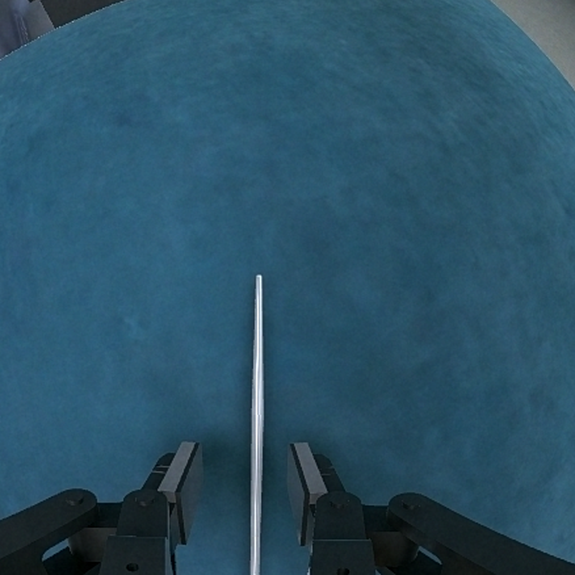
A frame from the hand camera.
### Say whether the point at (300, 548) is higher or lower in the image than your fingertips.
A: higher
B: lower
B: lower

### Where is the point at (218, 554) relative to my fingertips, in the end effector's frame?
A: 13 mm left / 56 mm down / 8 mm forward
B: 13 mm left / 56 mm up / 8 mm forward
A: 13 mm left / 56 mm down / 8 mm forward

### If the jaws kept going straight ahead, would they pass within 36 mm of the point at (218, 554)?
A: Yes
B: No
B: No

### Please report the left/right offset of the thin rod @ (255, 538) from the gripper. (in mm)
4 mm right

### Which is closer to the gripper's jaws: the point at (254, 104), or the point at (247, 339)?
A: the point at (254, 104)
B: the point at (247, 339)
B: the point at (247, 339)

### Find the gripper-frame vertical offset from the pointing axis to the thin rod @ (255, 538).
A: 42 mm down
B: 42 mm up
A: 42 mm down

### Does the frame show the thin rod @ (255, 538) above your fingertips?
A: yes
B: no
B: no

